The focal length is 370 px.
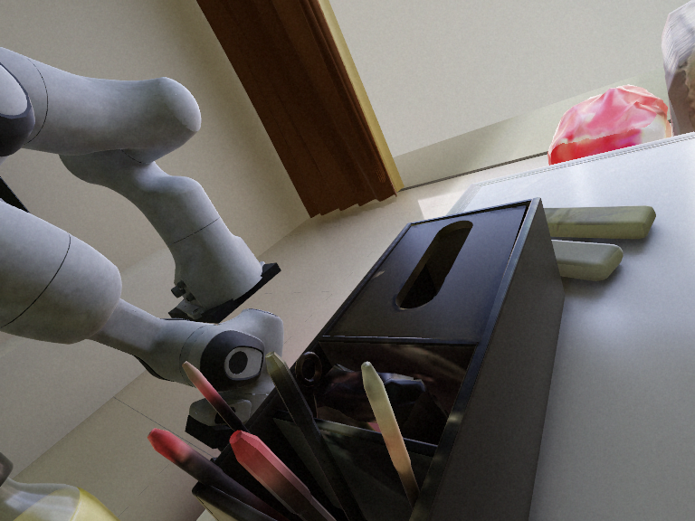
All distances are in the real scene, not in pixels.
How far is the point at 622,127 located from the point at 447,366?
1152 millimetres

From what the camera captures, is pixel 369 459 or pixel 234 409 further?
pixel 234 409

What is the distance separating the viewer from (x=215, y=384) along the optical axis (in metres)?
0.516

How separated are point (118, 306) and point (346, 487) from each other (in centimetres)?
43.6

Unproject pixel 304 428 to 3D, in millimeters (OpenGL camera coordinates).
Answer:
(-21, -83, -183)

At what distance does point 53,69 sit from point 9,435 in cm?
165.7

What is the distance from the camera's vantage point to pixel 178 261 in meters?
0.683

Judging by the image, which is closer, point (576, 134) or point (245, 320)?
point (245, 320)

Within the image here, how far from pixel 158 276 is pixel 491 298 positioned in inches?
78.40

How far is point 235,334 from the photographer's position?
0.546m

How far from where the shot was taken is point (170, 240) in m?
0.657

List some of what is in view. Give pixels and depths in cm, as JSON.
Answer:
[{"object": "tan stick", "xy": [404, 468], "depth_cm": 12.3}, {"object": "yellowish bar", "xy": [621, 219], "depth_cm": 36.2}, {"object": "dark strip", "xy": [327, 466], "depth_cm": 19.0}, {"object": "whitish-grey bar", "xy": [603, 260], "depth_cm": 32.3}]

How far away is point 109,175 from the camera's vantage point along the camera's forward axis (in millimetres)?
613

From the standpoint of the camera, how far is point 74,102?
472 millimetres

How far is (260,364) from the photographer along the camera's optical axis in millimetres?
570

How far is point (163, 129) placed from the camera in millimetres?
583

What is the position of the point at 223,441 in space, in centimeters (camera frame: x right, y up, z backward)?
(-18.0, -26.5, -53.8)

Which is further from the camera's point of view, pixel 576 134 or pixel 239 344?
pixel 576 134
